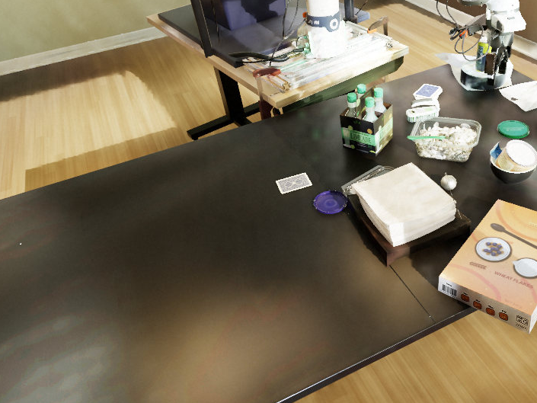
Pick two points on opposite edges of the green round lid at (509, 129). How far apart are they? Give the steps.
True span ≈ 9.2 cm
Opposite edges: (497, 129), (529, 129)
Apparent span = 529 - 497 = 32 px
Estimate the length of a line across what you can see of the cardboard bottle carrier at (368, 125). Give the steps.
True span ≈ 18.7 cm
Opposite edges: (343, 147), (392, 105)
Apparent span = sqrt((392 - 343)^2 + (147 - 105)^2) = 65 px
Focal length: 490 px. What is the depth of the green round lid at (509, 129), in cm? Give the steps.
Depth = focal length * true span / apparent span = 490 * 9.2 / 32 = 140.9 cm
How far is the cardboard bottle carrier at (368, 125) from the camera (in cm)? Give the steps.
Depth = focal length * true span / apparent span = 490 * 18.7 / 65 = 141.0 cm
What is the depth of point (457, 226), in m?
1.108
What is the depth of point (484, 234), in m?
1.073
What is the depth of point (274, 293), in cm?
105.0
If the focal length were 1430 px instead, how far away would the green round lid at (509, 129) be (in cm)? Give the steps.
Depth = focal length * true span / apparent span = 1430 * 9.2 / 32 = 411.1 cm
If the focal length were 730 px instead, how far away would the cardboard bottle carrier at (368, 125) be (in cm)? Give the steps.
Depth = focal length * true span / apparent span = 730 * 18.7 / 65 = 210.0 cm
